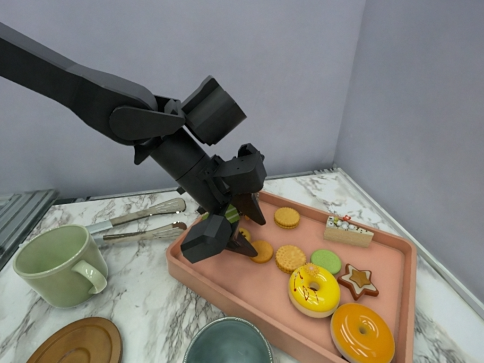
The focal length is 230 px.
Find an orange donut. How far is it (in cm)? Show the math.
Pixel: (365, 341)
Endpoints: (331, 332), (391, 332)
Size in the image = 391 − 331 = 60 px
True size ≈ 6.5 cm
Depth = focal length × true size / size in the image = 230 × 6.5 / 60 = 24.9 cm
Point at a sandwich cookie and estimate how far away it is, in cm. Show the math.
Pixel: (281, 217)
Endpoints: (274, 216), (299, 220)
Size in the image = √((299 − 274)² + (220 − 216)²) = 25 px
True size ≈ 4.7 cm
Depth = focal length × true size / size in the image = 230 × 4.7 / 25 = 43.2 cm
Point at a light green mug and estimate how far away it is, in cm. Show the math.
Pixel: (47, 265)
Endpoints: (41, 233), (82, 302)
Size in the image = √((82 − 41)² + (302 − 233)²) = 80 px
True size ≈ 11.8 cm
Depth = focal length × true size / size in the image = 230 × 11.8 / 80 = 33.9 cm
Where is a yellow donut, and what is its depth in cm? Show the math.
Pixel: (309, 303)
Endpoints: (303, 313), (325, 269)
Size in the image = √((325 − 303)² + (313 − 269)²) = 49 px
True size ≈ 6.5 cm
Depth = focal length × true size / size in the image = 230 × 6.5 / 49 = 30.5 cm
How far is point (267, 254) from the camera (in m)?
0.37
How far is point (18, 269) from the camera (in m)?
0.29
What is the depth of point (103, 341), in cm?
29.3
